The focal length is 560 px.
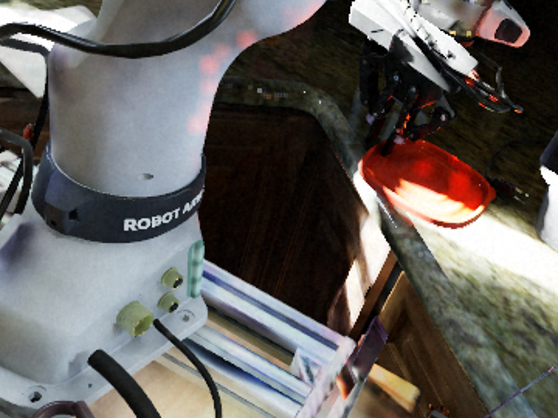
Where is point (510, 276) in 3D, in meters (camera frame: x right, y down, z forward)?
(0.251, 0.073, 0.578)

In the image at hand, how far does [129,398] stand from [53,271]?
10.6 cm

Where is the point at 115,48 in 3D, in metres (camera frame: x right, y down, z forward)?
(-0.069, -0.068, 0.251)

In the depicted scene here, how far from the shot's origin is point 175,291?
49.4 centimetres

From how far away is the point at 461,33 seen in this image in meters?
0.555

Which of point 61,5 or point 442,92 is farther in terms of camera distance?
point 61,5

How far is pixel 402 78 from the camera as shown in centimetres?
63.4

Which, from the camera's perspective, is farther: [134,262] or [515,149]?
[515,149]

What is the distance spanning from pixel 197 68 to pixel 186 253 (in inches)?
6.85

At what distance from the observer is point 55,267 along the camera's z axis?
416 millimetres

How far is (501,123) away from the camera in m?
0.869

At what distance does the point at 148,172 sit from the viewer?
40.4cm

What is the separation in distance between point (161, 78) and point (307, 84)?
0.482 meters

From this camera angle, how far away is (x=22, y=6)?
30.72 inches

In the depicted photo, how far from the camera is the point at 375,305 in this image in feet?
2.424

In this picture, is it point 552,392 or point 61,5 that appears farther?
point 61,5

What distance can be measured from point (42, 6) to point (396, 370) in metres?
0.666
